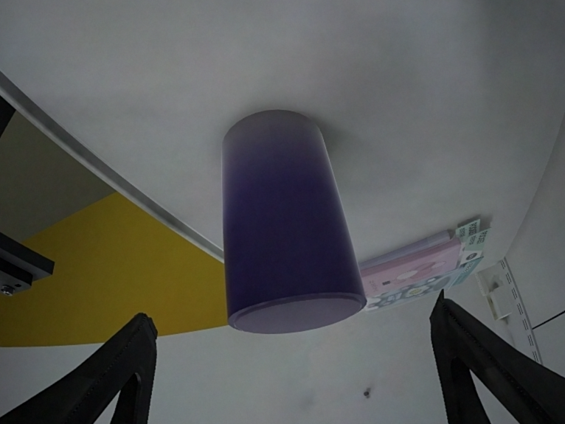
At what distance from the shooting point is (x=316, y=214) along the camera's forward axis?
11.6 centimetres

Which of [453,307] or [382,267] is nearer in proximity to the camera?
[453,307]

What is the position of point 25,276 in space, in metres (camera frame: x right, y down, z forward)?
(-0.214, 0.060, 0.218)

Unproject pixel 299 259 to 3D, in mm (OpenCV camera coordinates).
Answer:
(5, 15, 104)

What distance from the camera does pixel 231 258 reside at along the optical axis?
0.117m

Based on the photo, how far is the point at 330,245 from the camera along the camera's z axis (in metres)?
0.111

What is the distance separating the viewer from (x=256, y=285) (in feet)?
0.340

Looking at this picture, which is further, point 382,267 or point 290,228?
point 382,267

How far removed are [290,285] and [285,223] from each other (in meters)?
0.022

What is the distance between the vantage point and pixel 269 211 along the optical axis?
0.379ft

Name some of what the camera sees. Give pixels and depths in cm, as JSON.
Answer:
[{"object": "pale lavender slab", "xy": [437, 241], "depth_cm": 27.7}, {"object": "small purple can", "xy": [302, 240], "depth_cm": 10.8}]

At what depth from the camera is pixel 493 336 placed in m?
0.072

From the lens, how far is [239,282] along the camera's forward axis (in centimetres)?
10.9

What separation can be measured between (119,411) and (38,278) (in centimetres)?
22.2

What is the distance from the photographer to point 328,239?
11.2 cm

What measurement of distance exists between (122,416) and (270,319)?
6.1 centimetres

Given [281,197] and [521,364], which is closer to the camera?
[521,364]

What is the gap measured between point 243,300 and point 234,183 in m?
0.048
